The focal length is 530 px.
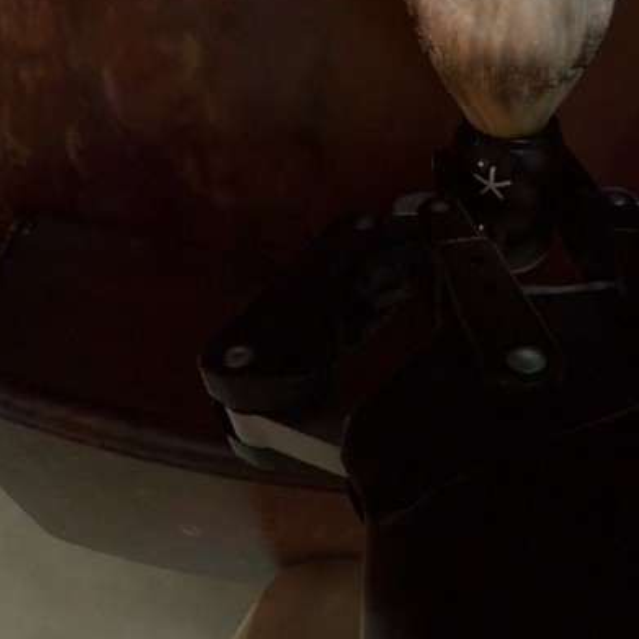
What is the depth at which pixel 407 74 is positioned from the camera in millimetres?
189

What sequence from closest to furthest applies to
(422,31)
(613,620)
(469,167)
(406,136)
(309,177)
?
(613,620) → (422,31) → (469,167) → (406,136) → (309,177)

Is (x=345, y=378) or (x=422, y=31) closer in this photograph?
(x=422, y=31)

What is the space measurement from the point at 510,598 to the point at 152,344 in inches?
8.39

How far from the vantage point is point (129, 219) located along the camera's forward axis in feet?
0.870

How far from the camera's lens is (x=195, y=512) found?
238mm

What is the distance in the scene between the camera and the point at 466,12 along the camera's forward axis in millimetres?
92

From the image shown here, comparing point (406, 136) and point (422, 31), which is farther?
point (406, 136)

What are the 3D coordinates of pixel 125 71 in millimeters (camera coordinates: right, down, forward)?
(-87, -100, 199)

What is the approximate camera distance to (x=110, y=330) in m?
0.232

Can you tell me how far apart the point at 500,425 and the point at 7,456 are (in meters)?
0.247

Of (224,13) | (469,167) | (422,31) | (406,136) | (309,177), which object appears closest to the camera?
(422,31)

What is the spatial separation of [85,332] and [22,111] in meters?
0.110

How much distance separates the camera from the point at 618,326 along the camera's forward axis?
0.086 m

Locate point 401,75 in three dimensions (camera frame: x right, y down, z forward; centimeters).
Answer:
(3.1, -9.5, 19.0)

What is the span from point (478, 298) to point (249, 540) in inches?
8.82

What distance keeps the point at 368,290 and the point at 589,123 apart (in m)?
0.144

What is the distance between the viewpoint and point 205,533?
10.47 inches

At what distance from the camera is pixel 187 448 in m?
0.195

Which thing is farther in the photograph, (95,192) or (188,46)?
(95,192)

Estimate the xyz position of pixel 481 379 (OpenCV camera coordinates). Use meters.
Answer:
(0.026, 0.010, 0.083)

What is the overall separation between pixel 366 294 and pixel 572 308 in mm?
51

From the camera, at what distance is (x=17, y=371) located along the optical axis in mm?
210
